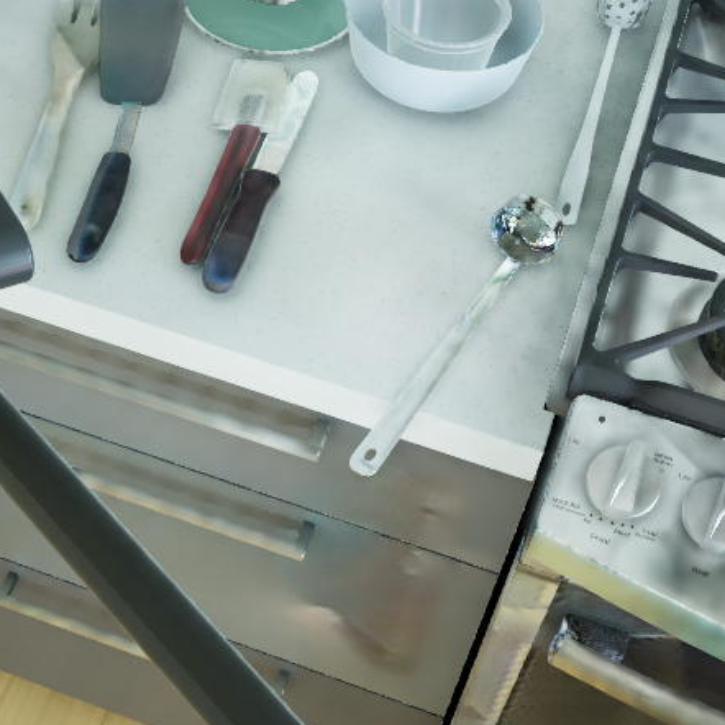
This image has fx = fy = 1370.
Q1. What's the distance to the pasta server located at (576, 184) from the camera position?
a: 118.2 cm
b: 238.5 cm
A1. a

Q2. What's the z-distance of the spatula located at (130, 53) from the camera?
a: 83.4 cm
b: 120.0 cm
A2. b

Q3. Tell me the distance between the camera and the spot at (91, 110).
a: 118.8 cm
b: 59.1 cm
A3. a

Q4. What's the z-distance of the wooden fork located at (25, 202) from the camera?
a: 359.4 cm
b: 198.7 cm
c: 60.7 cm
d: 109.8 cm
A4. d

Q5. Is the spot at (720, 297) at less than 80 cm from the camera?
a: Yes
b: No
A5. b

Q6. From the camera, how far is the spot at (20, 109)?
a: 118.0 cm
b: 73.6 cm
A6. a

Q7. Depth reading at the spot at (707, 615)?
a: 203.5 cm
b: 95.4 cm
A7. b

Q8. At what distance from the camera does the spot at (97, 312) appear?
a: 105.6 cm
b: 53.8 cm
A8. a

